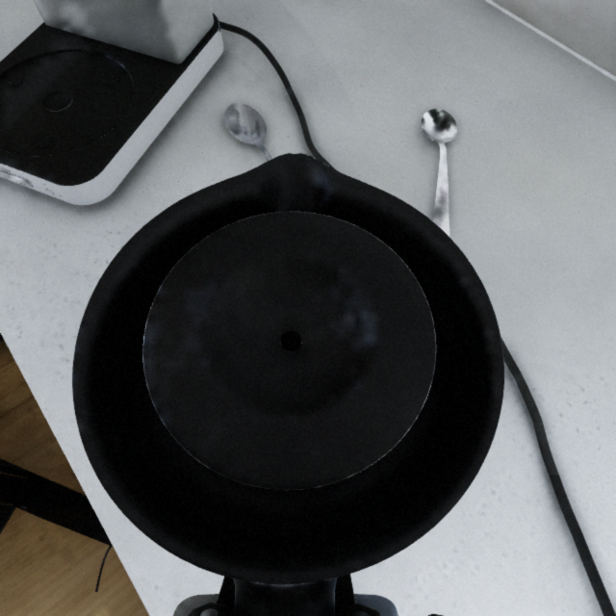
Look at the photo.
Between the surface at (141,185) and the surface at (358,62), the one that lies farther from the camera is the surface at (358,62).
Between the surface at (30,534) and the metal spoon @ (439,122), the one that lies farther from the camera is the surface at (30,534).
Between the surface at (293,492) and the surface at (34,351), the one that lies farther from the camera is the surface at (34,351).
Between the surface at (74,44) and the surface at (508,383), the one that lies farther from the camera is the surface at (74,44).
